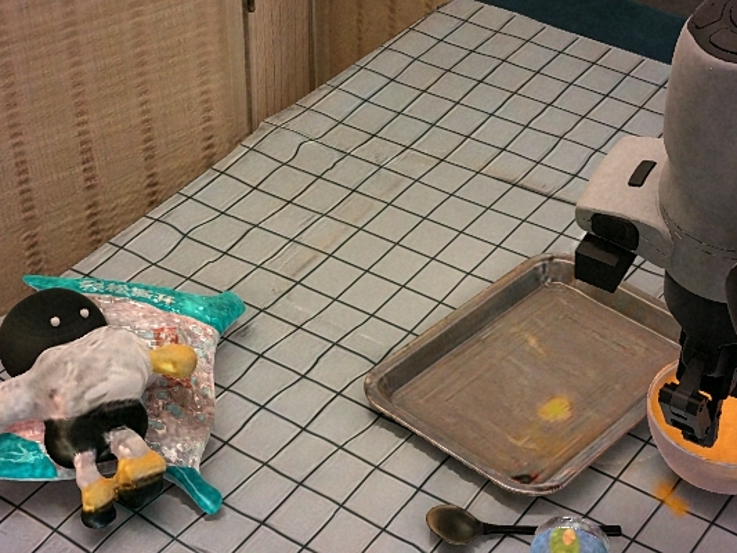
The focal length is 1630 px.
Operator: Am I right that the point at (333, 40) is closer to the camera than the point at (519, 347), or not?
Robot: No
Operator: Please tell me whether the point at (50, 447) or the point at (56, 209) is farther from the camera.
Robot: The point at (56, 209)
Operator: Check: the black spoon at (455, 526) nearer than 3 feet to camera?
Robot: No
